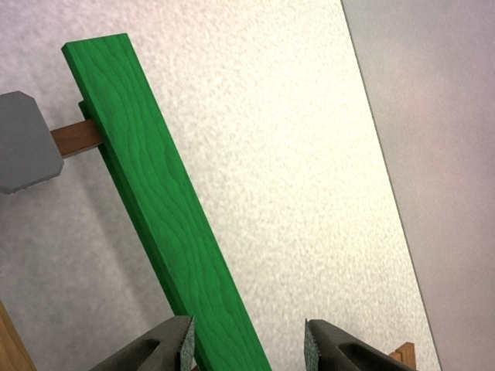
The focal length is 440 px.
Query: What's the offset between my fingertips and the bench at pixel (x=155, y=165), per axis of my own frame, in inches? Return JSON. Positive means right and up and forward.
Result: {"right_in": -1.5, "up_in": 1.5, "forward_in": 2.6}
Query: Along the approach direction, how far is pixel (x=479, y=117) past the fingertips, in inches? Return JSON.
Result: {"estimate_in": 9.3}
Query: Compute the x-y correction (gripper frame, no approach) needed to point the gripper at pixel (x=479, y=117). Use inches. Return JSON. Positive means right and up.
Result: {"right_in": 7.2, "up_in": 1.5}
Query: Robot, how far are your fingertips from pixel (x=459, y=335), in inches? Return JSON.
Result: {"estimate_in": 13.5}
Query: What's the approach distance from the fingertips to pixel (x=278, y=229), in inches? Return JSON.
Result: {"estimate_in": 6.8}
